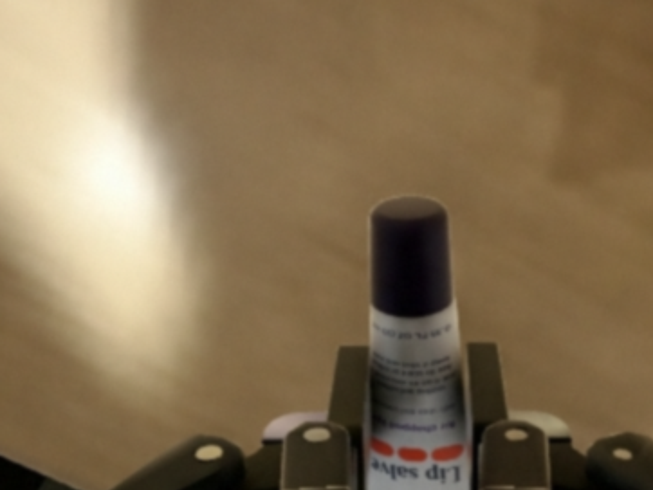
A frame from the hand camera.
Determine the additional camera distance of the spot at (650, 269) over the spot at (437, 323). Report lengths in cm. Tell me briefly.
It's 7.3 cm farther away.
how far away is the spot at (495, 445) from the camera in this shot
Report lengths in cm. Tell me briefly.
About 16.7 cm.
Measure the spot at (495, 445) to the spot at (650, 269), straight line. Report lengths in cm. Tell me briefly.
Somewhere around 12.2 cm.
